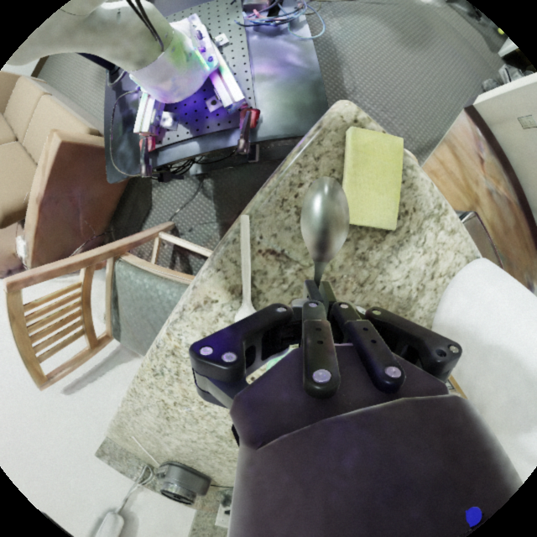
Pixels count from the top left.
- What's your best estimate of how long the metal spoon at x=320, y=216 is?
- around 6.1 cm
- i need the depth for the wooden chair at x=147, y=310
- around 72.3 cm
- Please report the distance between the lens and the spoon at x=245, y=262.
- around 29.1 cm
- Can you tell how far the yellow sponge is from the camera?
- around 22.8 cm
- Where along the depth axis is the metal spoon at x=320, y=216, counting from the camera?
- around 13.5 cm
